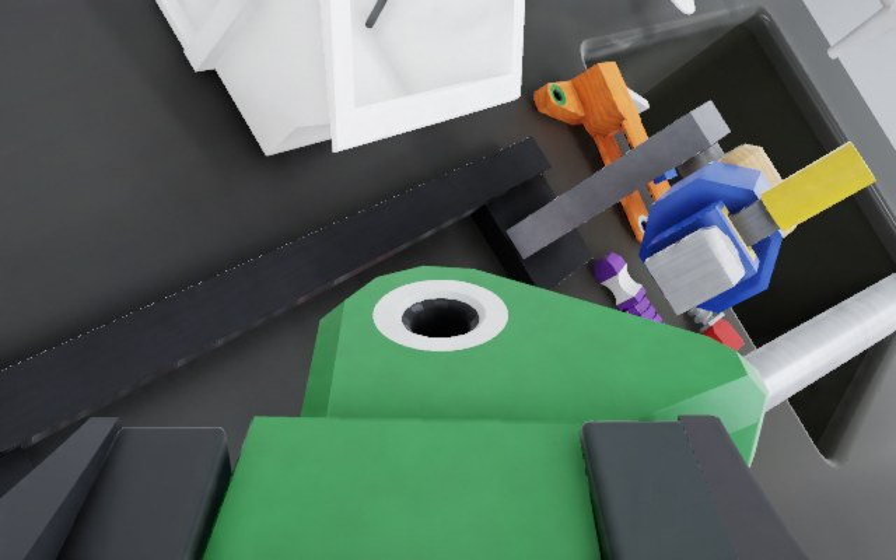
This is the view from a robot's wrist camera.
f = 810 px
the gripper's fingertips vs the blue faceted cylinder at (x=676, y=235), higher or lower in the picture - lower
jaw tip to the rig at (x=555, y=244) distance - 0.434 metres
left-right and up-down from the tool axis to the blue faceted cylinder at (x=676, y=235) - right: 0.093 metres, down: 0.081 metres
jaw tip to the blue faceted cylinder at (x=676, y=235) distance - 0.256 metres
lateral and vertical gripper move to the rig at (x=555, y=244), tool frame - right: 0.071 metres, down: 0.170 metres
